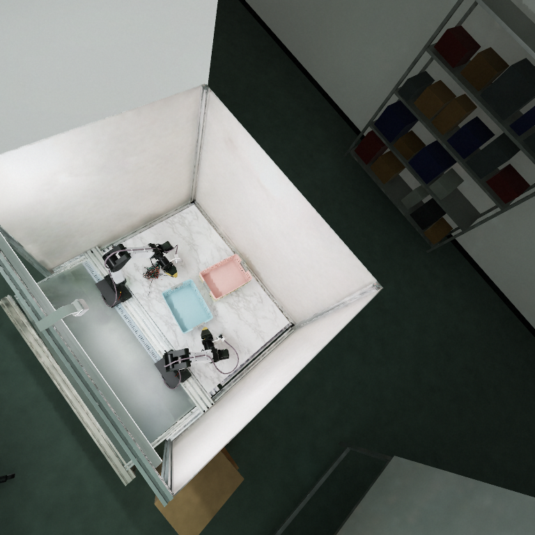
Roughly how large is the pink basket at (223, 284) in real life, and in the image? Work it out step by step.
Physical size ~ 30.1 cm
Opposite edges: (206, 286), (245, 265)
Size in pixels = sqrt((245 - 206)**2 + (286 - 265)**2) = 44 px
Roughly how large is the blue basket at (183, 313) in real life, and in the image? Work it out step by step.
Physical size ~ 30.1 cm
Opposite edges: (176, 284), (198, 326)
Size in pixels = sqrt((198 - 176)**2 + (326 - 284)**2) = 47 px
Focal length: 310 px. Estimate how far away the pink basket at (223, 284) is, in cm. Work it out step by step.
Depth = focal length * physical size / size in pixels = 310 * 30.1 / 44 = 212.1 cm
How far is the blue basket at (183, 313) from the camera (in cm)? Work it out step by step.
Depth = focal length * physical size / size in pixels = 310 * 30.1 / 47 = 198.5 cm
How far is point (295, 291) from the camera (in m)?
1.945
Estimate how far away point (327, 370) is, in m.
2.956
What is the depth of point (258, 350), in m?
2.073
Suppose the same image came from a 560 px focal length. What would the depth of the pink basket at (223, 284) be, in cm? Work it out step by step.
Depth = focal length * physical size / size in pixels = 560 * 30.1 / 44 = 383.1 cm
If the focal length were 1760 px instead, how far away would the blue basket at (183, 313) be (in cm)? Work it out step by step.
Depth = focal length * physical size / size in pixels = 1760 * 30.1 / 47 = 1127.1 cm
